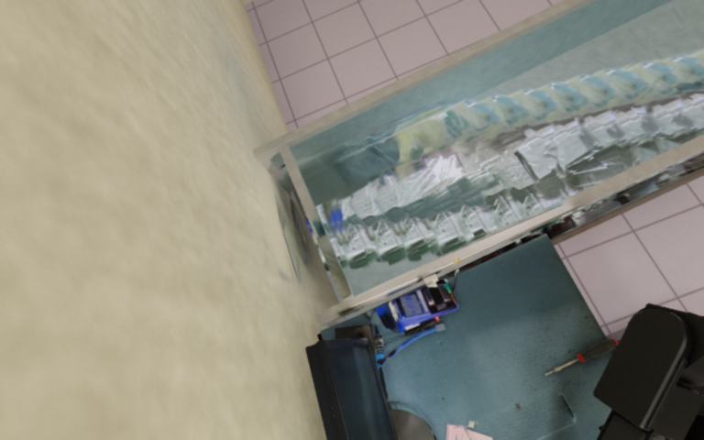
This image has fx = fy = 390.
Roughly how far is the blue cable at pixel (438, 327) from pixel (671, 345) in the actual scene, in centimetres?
Straight line: 43.7 cm.

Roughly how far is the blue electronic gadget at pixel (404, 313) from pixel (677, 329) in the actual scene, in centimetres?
Straight line: 48.3 cm.

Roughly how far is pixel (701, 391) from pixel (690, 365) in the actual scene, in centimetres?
Straight line: 95.0 cm.

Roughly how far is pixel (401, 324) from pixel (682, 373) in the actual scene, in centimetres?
Straight line: 48.6 cm.

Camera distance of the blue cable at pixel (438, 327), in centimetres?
It's roughly 89.1 cm from the lens.

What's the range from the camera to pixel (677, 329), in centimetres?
53.7 cm.

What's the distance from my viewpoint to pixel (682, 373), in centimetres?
Roughly 54.0 cm.

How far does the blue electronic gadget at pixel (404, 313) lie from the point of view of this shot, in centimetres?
It's roughly 88.1 cm from the lens.

